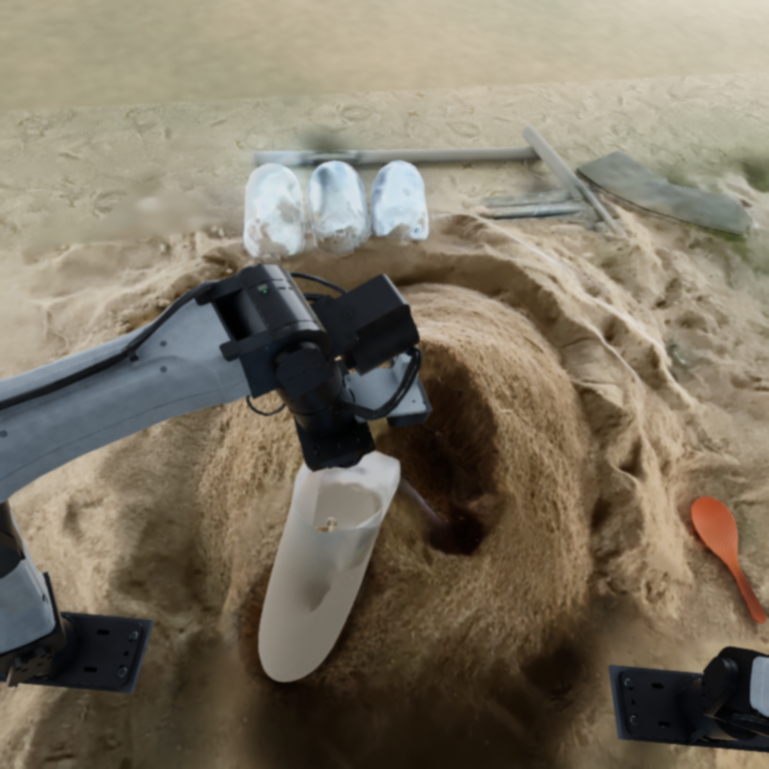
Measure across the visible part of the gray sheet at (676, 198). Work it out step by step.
Real span ≈ 44.9 cm
Endpoints: (589, 162), (748, 228)
Span in pixels = √((748 − 589)² + (228 − 162)²) = 172 px
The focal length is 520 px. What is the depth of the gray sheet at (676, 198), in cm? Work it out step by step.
Distance = focal length × real span ÷ span in pixels = 520 × 44.9 ÷ 172 = 135.7 cm
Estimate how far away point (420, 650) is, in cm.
71.8
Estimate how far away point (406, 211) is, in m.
1.105
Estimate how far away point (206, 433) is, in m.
0.882
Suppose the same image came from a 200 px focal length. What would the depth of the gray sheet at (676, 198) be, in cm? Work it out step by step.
Distance = focal length × real span ÷ span in pixels = 200 × 44.9 ÷ 172 = 52.2 cm
